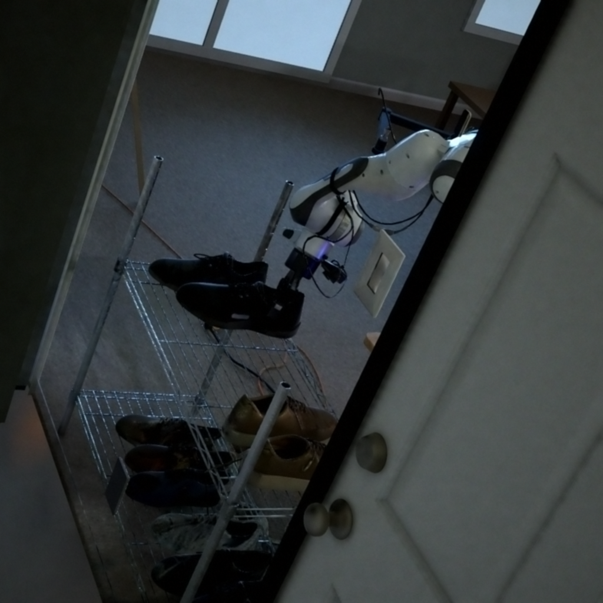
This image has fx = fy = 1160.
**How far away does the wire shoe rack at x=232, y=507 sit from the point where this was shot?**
approx. 2.32 metres

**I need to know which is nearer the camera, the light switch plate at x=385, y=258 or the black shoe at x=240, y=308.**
the light switch plate

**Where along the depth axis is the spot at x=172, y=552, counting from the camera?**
approx. 3.01 metres

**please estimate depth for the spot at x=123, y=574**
approx. 2.88 metres

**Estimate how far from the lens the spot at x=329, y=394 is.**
approx. 3.94 metres

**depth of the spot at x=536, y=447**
approx. 1.48 metres

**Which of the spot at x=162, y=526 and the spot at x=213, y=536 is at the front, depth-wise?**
the spot at x=213, y=536

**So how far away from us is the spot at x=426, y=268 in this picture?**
approx. 1.67 metres

